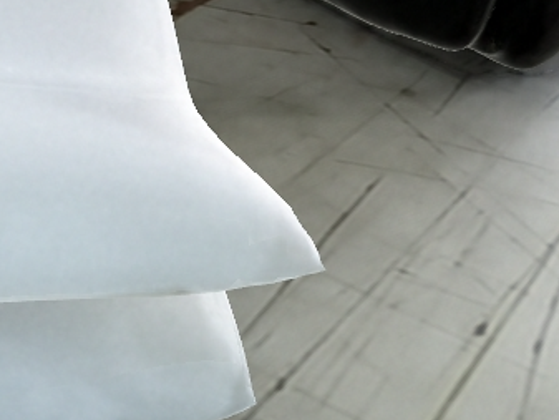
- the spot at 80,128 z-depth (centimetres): 30.5
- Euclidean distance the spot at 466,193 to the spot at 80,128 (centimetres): 24.9
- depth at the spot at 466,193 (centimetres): 52.1
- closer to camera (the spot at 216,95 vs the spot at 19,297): spot at 19,297
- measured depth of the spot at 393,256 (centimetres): 48.4
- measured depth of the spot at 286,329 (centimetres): 44.8
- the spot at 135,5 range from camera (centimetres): 39.1
